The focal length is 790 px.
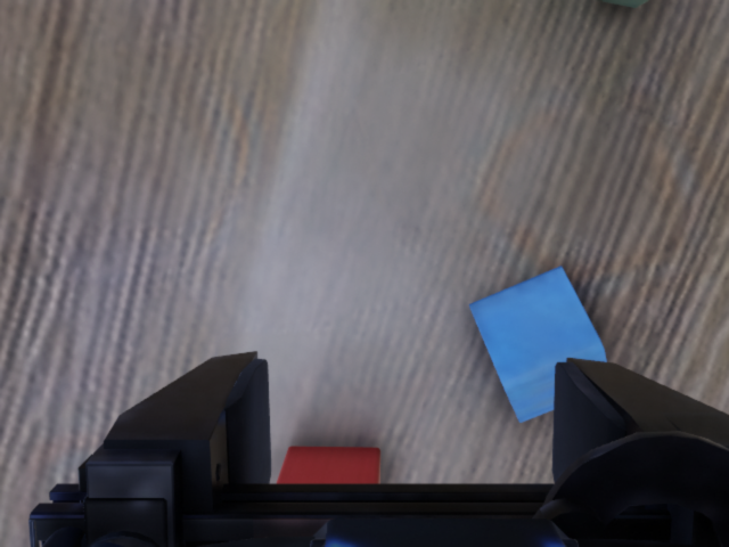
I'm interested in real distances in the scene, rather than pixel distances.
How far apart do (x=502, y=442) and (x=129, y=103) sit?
15.0cm

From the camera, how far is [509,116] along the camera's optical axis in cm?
22.3

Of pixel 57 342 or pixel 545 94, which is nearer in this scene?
pixel 545 94

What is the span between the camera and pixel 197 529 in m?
0.099

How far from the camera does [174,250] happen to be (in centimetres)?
23.5

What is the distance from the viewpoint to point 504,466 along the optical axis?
0.243m

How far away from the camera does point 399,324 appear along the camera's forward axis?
23.6 cm

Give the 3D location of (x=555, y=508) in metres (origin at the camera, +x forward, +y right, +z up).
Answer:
(0.087, 0.021, -0.026)

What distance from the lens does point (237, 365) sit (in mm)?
134

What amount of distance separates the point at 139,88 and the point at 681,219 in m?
0.160

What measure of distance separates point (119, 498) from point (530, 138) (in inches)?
6.46

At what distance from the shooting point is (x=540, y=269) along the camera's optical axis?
9.10 inches

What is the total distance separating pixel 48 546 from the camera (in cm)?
9.4

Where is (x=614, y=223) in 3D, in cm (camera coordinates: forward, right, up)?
(22.8, 7.2, 1.4)

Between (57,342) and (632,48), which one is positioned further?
(57,342)

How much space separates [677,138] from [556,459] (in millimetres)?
120
